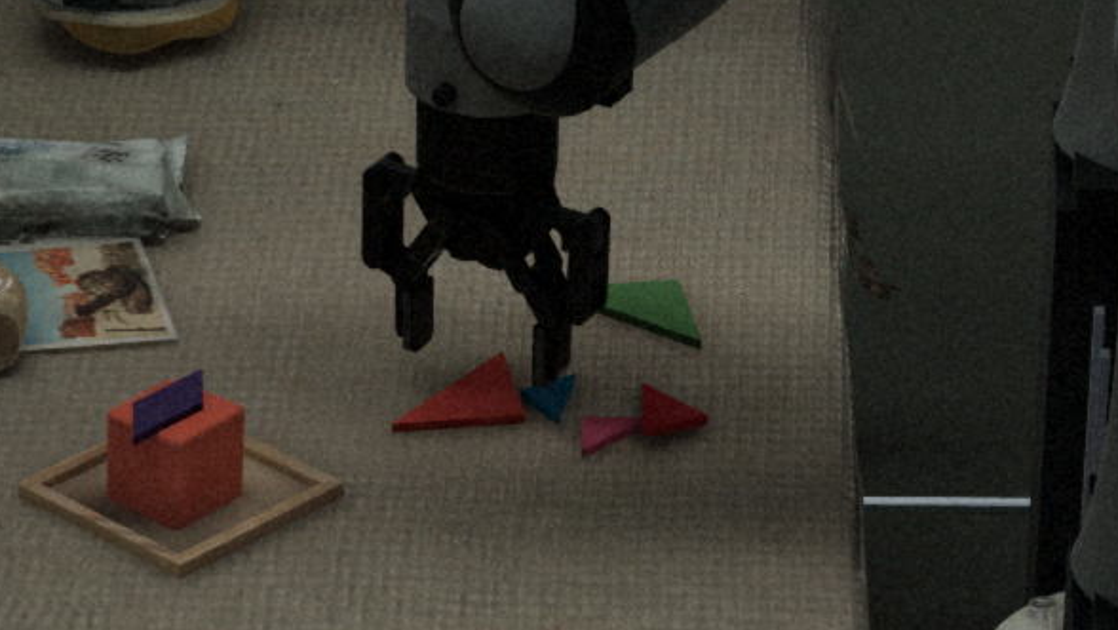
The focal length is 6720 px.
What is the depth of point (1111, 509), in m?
3.395
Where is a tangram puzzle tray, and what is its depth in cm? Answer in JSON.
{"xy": [267, 467], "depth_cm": 354.2}
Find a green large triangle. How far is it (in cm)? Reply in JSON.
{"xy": [632, 307], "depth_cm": 370.0}
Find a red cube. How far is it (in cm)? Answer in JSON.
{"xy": [192, 461], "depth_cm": 347.2}
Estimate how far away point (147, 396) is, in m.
3.491
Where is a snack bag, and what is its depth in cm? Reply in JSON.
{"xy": [143, 170], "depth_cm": 377.5}
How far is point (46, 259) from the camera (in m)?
3.746
